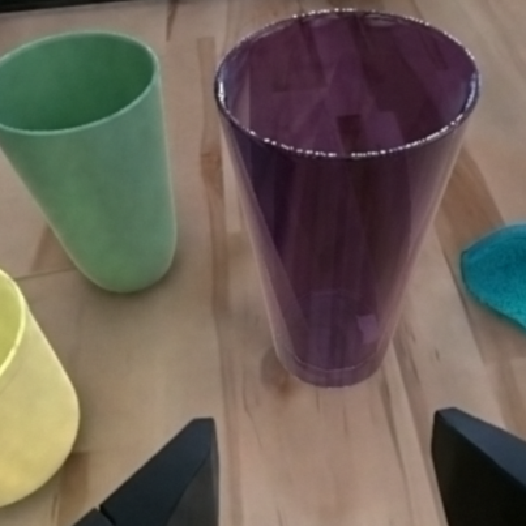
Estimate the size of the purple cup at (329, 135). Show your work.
Real size: about 12.7 cm
Edges: (267, 309), (374, 10)
Size in pixels = sqrt((374 - 267)^2 + (309 - 10)^2) = 318 px
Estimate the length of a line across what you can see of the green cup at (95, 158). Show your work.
Real size: about 7.6 cm
Edges: (32, 198), (164, 116)
Size in pixels = sqrt((164 - 32)^2 + (198 - 116)^2) = 155 px
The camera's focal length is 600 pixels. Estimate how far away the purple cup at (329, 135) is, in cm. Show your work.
Depth = focal length * real size / size in pixels = 600 * 12.7 / 318 = 24.0 cm
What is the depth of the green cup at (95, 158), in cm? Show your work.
Depth = focal length * real size / size in pixels = 600 * 7.6 / 155 = 29.4 cm
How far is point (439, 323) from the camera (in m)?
0.335
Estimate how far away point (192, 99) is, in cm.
47.8
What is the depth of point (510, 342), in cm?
32.5
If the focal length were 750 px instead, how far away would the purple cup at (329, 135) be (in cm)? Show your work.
Depth = focal length * real size / size in pixels = 750 * 12.7 / 318 = 30.0 cm
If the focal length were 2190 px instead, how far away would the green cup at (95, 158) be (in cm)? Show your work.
Depth = focal length * real size / size in pixels = 2190 * 7.6 / 155 = 107.4 cm
